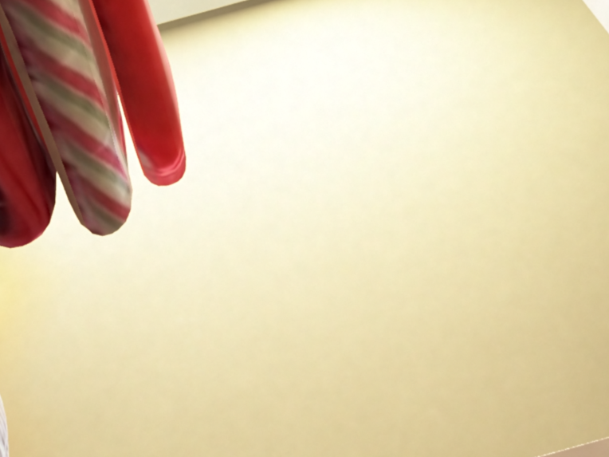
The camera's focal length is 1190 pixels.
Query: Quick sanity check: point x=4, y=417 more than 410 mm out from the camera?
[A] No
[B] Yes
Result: B
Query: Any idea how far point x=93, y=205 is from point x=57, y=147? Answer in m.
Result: 0.025 m.
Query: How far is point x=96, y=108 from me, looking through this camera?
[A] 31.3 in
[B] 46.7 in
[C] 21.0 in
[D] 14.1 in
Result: D
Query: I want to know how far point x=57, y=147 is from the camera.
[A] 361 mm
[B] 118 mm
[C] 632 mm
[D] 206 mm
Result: A
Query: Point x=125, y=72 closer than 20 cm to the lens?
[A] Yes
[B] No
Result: B
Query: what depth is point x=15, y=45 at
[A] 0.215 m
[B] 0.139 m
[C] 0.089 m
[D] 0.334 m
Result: D
